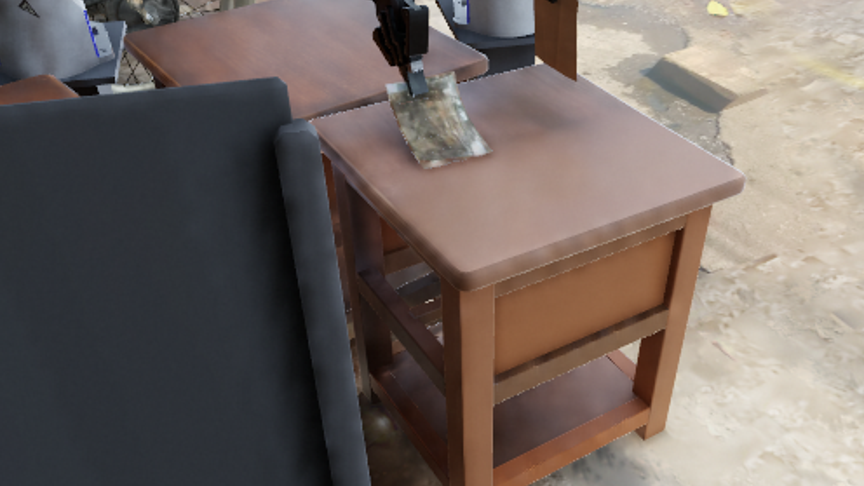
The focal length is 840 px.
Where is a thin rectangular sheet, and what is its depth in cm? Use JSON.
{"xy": [441, 124], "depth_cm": 104.1}
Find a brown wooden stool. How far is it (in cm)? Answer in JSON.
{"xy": [572, 281], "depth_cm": 100.4}
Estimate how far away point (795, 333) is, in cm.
150.5
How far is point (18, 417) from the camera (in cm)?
45.8
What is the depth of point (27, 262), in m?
0.426
